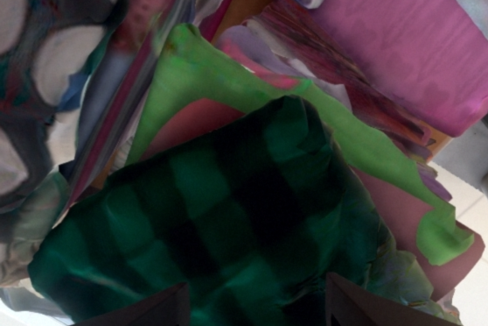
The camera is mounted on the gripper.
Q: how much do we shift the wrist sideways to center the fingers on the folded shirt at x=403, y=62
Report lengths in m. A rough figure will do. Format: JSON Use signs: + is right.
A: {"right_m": 0.08}
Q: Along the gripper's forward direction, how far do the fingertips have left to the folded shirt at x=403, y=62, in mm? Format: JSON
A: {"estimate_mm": 143}
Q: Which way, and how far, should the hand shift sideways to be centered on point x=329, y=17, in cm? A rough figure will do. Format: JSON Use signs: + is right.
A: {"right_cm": 4}
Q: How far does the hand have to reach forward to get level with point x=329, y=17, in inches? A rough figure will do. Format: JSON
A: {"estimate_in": 6}
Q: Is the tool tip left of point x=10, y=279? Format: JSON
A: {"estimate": false}
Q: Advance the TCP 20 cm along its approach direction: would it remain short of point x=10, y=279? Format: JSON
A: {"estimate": false}
